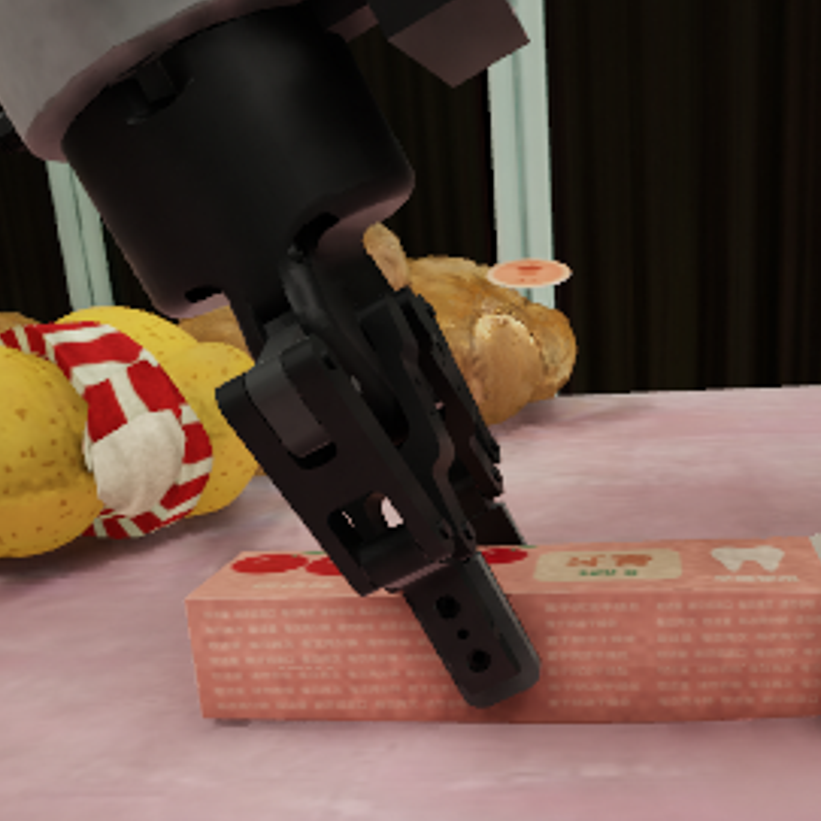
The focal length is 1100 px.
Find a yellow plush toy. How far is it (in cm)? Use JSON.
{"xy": [98, 452], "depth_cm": 41.0}
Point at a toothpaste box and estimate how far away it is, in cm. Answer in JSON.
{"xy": [604, 613], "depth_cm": 28.5}
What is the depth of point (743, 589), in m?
0.281
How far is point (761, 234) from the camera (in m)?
1.127
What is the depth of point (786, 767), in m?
0.266
